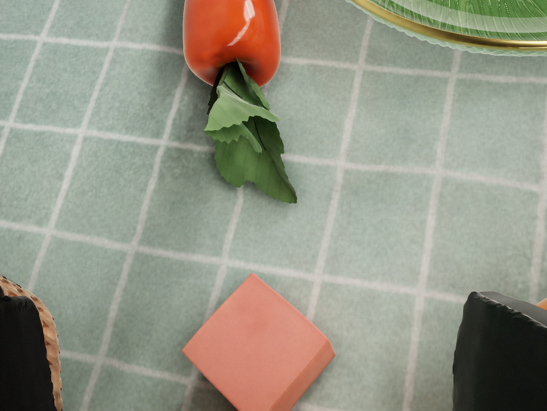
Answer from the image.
Prompt: How far does the red block at 251,333 sit from the red carrot at 223,50? Use a full sentence.
Response: The distance separating the red carrot at 223,50 and the red block at 251,333 is roughly 4.4 in.

Prompt: Who is nearer to the camera, the red carrot at 223,50 or the red block at 251,333? Use a full sentence.
Response: Depth-wise, of the red carrot at 223,50 and the red block at 251,333, the nearer is the red block.

Prompt: Need the farther of the spot at 137,59 and the spot at 481,289 from the camera. Use a full sentence.
Response: Of the spot at 137,59 and the spot at 481,289, the more distant from the viewpoint is the spot at 137,59.

Prompt: Report the point-to-point distance between the spot at 397,119 and the spot at 501,231. Use a full sentence.
Response: The distance from the spot at 397,119 to the spot at 501,231 is 2.4 in.

Prompt: Depth of the spot at 189,193 from the viewer? Use a full sentence.
Response: The distance between the lens and the spot at 189,193 is 10.3 in.

